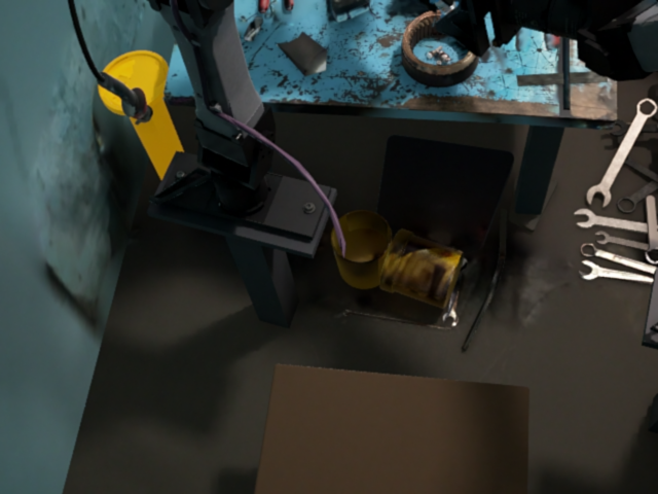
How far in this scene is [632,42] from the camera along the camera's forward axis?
81.2 cm

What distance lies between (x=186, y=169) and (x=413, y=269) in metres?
0.405

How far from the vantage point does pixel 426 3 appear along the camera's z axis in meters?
1.041

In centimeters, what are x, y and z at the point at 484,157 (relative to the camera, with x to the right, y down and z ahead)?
(26.8, -15.3, 145.5)

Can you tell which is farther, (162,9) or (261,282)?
(261,282)

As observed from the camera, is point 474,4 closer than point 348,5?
Yes

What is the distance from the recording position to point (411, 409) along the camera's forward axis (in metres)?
1.070

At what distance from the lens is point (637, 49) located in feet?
2.660

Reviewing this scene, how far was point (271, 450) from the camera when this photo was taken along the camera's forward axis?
41.75 inches

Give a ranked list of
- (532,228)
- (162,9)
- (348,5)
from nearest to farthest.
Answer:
(162,9) → (348,5) → (532,228)

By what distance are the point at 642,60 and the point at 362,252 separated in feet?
2.100

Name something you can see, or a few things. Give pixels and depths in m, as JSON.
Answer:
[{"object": "stained yellow container", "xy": [437, 276], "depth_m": 1.302}, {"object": "silver spanner", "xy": [647, 268], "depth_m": 1.374}, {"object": "dark grey flat strip", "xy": [534, 79], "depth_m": 1.133}, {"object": "copper wound stator ring", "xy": [414, 64], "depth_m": 1.119}]

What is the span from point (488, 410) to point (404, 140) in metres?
0.582

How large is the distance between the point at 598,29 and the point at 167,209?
1.831 feet

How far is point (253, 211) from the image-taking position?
3.450 ft

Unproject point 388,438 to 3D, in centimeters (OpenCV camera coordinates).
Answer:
(7.4, 23.9, 105.5)

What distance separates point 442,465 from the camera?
1034 mm

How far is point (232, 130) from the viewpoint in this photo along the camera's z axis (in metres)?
0.925
